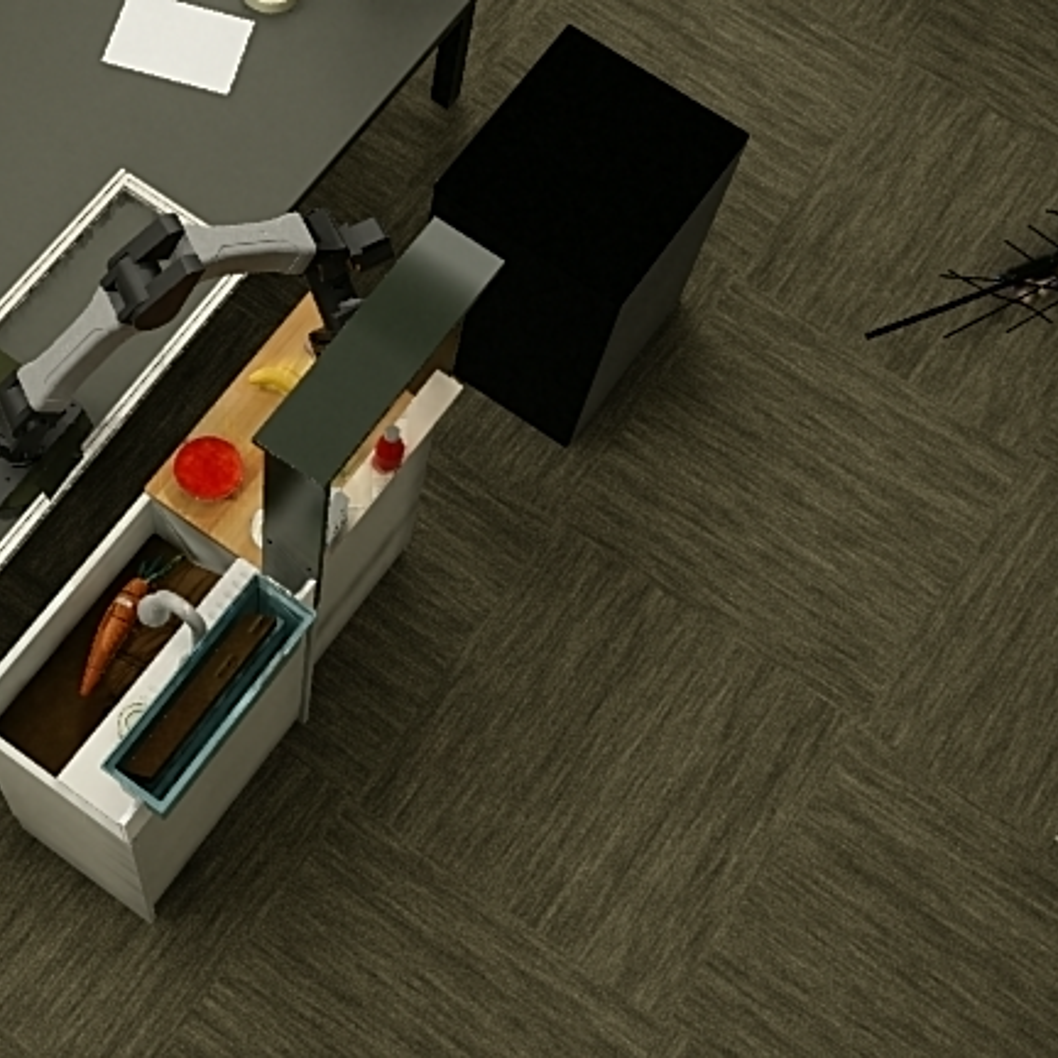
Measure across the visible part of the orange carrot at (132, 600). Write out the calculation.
True size ~ 20.7 cm
Opposite edges: (85, 670), (165, 553)
Size in the image = sqrt((165 - 85)**2 + (670 - 553)**2) = 142 px
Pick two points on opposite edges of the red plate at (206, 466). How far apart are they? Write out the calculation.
True size ~ 9.8 cm
Opposite edges: (173, 467), (244, 467)
Size in the image = 244 - 173 = 71 px
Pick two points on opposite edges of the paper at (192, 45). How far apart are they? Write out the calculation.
True size ~ 20.2 cm
Opposite edges: (115, 25), (241, 58)
Size in the image = sqrt((241 - 115)**2 + (58 - 25)**2) = 130 px
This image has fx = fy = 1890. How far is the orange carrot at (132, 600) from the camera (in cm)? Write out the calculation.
Depth = focal length * true size / size in the image = 1890 * 20.7 / 142 = 275.5 cm
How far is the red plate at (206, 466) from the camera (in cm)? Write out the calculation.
Depth = focal length * true size / size in the image = 1890 * 9.8 / 71 = 260.9 cm
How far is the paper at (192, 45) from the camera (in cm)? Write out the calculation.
Depth = focal length * true size / size in the image = 1890 * 20.2 / 130 = 293.7 cm
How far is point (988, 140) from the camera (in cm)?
356.7
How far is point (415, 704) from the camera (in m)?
3.10
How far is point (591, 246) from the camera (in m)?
2.84
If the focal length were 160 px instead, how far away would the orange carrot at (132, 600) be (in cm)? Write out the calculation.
Depth = focal length * true size / size in the image = 160 * 20.7 / 142 = 23.3 cm
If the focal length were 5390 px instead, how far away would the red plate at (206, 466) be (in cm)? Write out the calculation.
Depth = focal length * true size / size in the image = 5390 * 9.8 / 71 = 744.0 cm
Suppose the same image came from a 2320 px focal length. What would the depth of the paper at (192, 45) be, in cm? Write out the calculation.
Depth = focal length * true size / size in the image = 2320 * 20.2 / 130 = 360.5 cm
